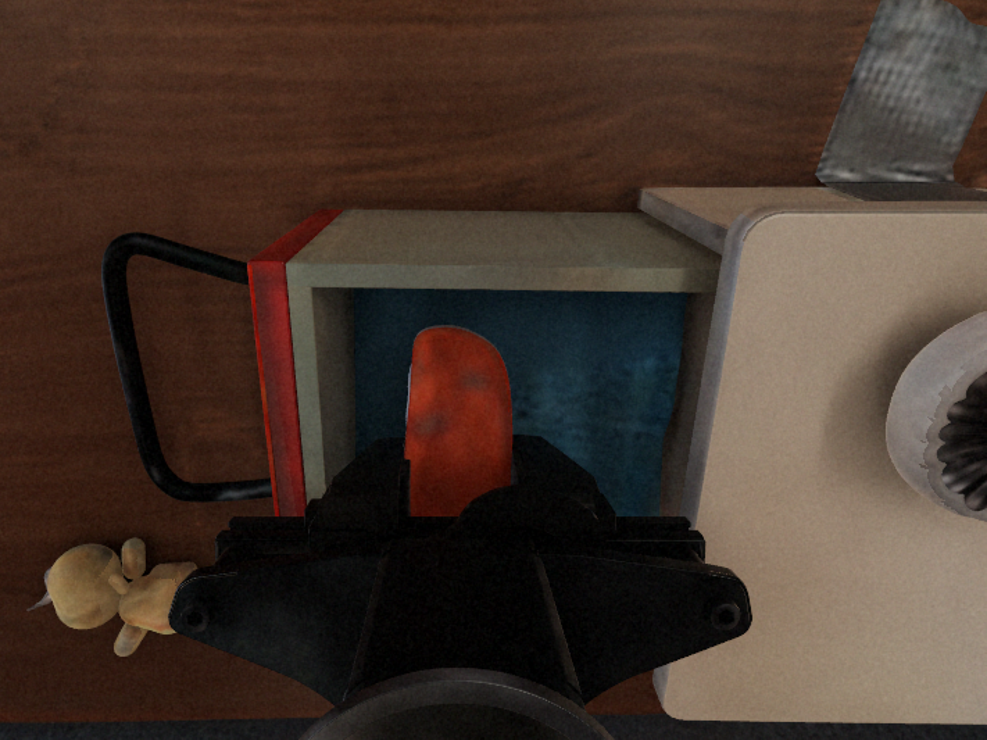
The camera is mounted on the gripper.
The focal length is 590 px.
alignment move for the pale yellow plush toy located at (74, 578) in metres? left 0.167 m; down 0.077 m
How much reach is still needed along the approach axis to get level with the pale yellow plush toy located at (74, 578) in metres? 0.080 m
